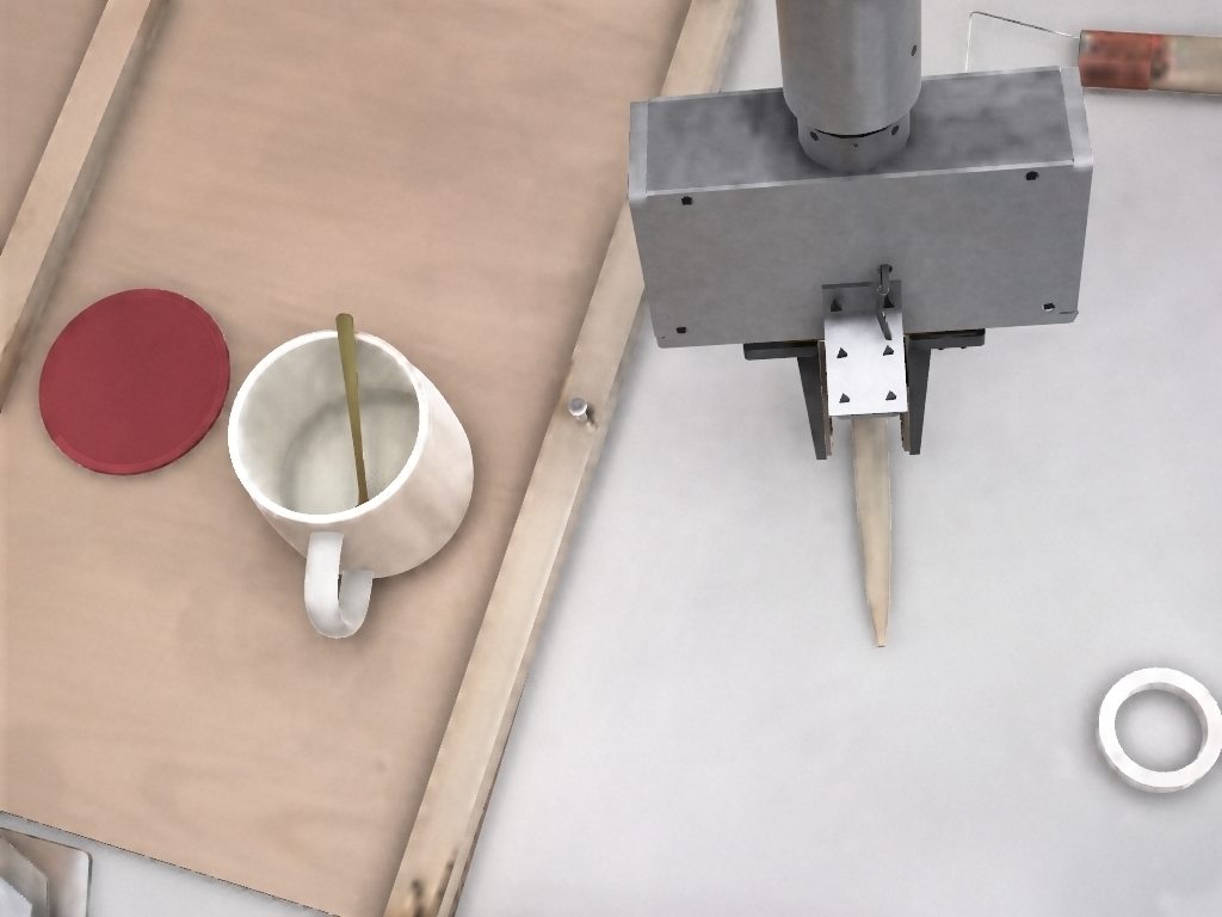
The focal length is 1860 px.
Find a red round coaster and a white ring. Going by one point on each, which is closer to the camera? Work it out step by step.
Red round coaster: pixel (116, 393), depth ≈ 83.0 cm
White ring: pixel (1165, 676), depth ≈ 71.9 cm
Compare the depths: 71.9 < 83.0
Closer to the camera: white ring
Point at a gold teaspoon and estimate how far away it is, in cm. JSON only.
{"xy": [349, 342], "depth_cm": 73.6}
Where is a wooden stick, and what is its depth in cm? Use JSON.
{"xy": [869, 437], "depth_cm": 77.2}
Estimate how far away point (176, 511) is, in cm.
81.0
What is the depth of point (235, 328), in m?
0.835
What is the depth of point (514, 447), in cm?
79.8
